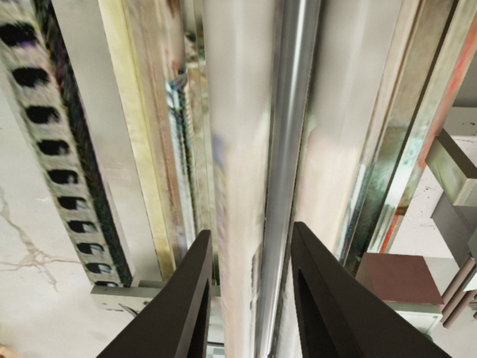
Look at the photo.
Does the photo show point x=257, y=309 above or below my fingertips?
Below.
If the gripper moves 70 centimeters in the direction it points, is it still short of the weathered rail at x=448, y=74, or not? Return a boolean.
False
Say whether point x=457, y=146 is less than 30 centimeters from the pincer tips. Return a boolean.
False
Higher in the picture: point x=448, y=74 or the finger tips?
Point x=448, y=74.
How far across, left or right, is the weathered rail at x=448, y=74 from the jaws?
Right 22.8 centimeters.
